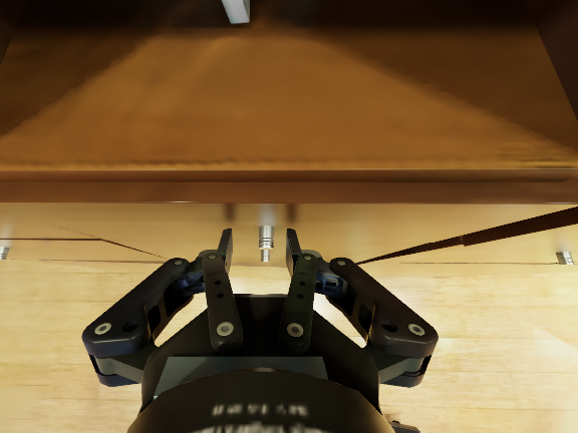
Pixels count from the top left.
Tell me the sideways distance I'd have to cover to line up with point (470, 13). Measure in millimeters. 134 mm right
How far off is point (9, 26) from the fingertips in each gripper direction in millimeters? 160 mm left, 143 mm up and 21 mm forward
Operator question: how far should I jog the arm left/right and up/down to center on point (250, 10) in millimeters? 6 mm left and 154 mm up
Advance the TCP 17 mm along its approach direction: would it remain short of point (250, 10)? yep
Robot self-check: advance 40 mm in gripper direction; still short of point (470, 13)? nope
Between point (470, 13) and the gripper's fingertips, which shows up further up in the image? point (470, 13)
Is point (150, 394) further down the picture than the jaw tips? yep
